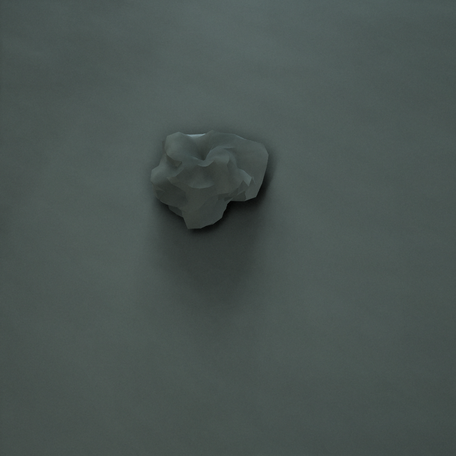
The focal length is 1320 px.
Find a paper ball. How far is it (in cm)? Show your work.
Position in the image: (199, 163)
Opposite edges: (159, 163), (255, 196)
Size in the image = sqrt((255 - 159)**2 + (196 - 163)**2) = 102 px
Real size ~ 3.9 cm
Depth = focal length * real size / size in the image = 1320 * 3.9 / 102 = 50.5 cm
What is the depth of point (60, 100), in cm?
53.5
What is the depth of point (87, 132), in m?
0.52
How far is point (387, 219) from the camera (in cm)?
48.9
